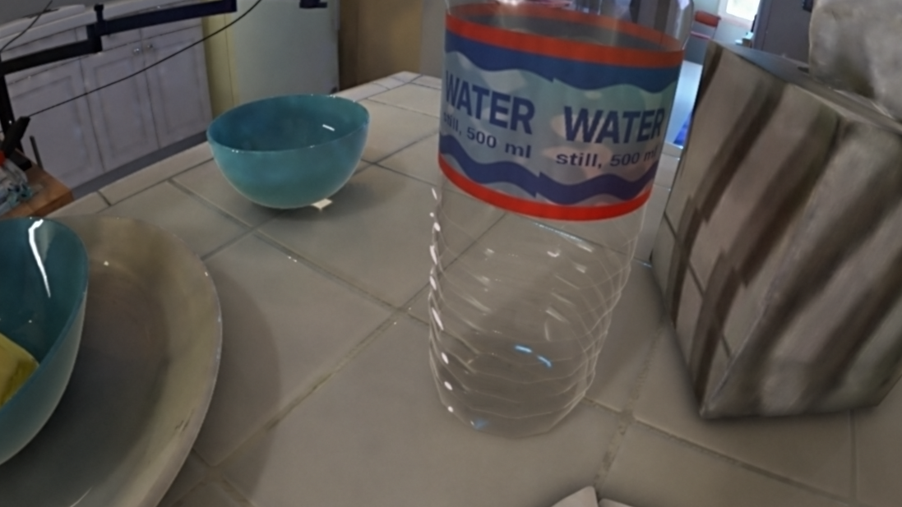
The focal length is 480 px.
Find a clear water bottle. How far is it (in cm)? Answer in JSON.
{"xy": [556, 43], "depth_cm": 8.9}
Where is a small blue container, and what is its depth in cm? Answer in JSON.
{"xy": [313, 139], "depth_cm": 32.8}
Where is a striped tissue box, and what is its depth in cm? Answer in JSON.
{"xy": [800, 306], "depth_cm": 13.5}
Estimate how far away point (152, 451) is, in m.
0.125
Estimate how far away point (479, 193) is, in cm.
11.5
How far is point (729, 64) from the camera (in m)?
0.174
